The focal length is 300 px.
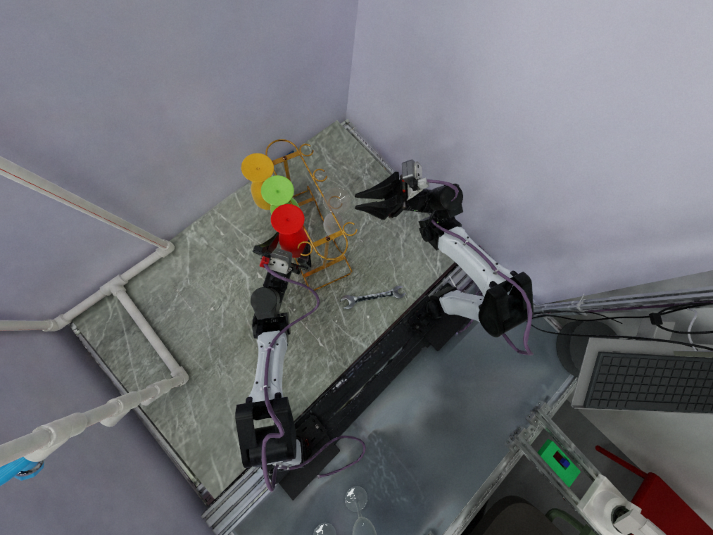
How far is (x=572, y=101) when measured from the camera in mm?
578

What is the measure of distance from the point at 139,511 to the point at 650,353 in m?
1.26

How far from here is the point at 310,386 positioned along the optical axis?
930 millimetres

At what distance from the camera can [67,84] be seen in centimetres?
47.8

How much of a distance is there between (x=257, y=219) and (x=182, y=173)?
0.897 feet

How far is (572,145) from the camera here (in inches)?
24.90

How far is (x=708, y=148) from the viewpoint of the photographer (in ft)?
1.62

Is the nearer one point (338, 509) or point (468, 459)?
point (338, 509)

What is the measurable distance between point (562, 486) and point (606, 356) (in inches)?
21.78

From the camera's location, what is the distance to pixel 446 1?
0.61 meters

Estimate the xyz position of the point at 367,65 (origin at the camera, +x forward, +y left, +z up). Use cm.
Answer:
(89.4, -3.1, 61.0)

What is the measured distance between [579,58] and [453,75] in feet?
0.88

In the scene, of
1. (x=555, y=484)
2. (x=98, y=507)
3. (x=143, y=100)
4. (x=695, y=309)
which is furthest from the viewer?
(x=555, y=484)

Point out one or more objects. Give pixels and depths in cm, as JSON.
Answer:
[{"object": "silver wrench", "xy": [353, 300], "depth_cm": 99.2}, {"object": "clear glass", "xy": [365, 528], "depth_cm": 70.8}, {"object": "gold wine glass rack", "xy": [336, 234], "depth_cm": 69.5}, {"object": "yellow wine glass", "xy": [260, 172], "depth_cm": 70.4}]

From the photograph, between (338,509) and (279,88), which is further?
(338,509)

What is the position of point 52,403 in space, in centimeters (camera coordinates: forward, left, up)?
(71.4, 73.6, -32.9)

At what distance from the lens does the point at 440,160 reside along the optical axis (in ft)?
3.11

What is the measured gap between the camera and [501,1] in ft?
1.80
